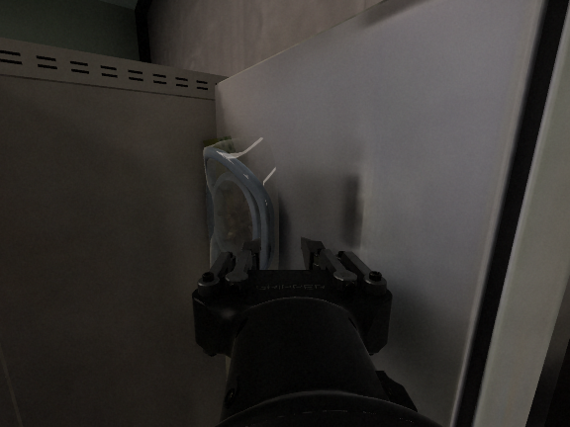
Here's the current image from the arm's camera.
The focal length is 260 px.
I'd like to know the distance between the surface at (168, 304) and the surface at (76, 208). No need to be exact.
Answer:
I'd say 7 inches.
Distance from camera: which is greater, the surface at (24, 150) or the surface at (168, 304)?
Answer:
The surface at (168, 304) is deeper.
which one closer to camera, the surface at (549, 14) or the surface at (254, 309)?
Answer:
The surface at (254, 309) is closest.
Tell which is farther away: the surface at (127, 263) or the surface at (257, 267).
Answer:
I think the surface at (127, 263).
